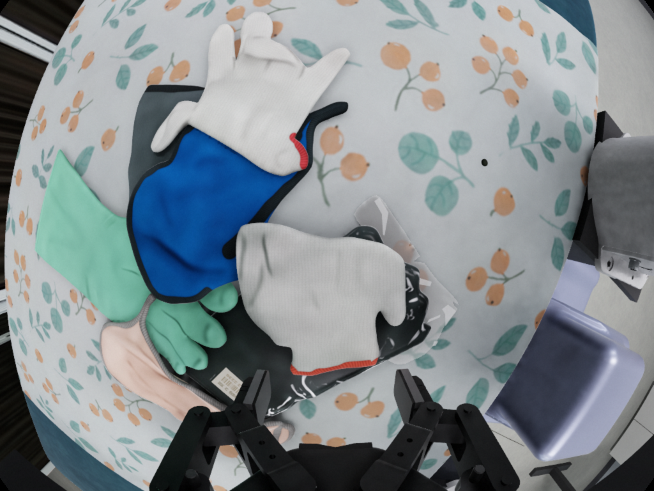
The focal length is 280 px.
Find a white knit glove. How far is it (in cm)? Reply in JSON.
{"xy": [327, 283], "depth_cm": 18.6}
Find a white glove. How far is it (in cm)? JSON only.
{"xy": [252, 98], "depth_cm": 18.9}
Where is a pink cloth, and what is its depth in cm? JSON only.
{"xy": [138, 353], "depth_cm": 21.4}
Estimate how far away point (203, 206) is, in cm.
19.5
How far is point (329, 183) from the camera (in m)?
0.204
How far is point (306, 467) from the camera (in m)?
0.082
